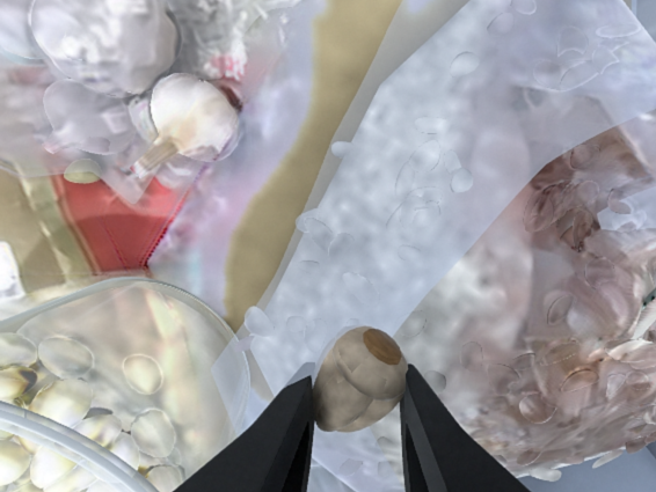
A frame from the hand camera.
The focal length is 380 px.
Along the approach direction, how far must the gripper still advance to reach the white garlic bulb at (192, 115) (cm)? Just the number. 10
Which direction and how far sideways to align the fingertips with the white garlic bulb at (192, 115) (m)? left 0.07
